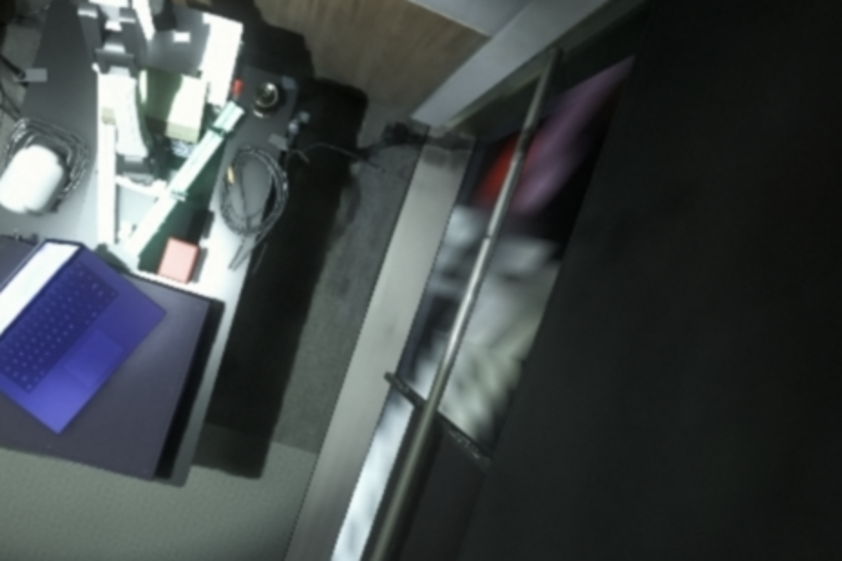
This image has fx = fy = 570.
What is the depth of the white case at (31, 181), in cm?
127.2
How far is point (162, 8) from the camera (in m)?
1.287
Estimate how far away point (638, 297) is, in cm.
90.6
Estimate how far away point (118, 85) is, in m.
1.069
